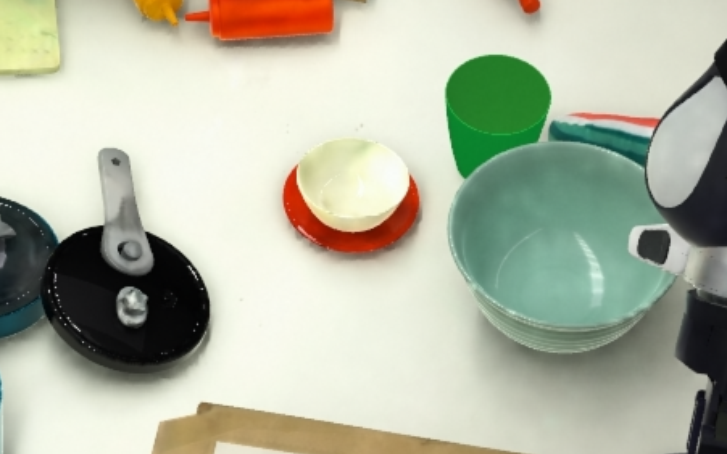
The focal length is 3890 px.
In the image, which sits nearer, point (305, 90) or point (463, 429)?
point (463, 429)

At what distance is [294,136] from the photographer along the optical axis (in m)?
2.891

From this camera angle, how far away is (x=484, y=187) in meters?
2.771

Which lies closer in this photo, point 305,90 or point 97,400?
point 97,400

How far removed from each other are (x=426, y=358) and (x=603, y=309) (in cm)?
13.3

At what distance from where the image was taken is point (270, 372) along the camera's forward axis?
108.41 inches

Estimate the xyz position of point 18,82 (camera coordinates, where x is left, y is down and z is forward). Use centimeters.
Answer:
(25.8, -10.8, 290.9)

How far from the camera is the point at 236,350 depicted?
276.5 centimetres

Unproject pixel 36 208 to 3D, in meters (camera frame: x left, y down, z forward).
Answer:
(0.238, -0.014, 2.835)

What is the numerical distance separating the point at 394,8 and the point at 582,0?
0.146m

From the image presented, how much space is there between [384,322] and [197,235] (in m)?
0.155

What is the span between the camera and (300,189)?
280.5 cm

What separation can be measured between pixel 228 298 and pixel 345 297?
8.5 centimetres

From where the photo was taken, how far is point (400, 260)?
2.823m

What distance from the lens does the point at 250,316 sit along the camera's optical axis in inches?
109.61

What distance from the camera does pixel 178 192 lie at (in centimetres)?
285.2
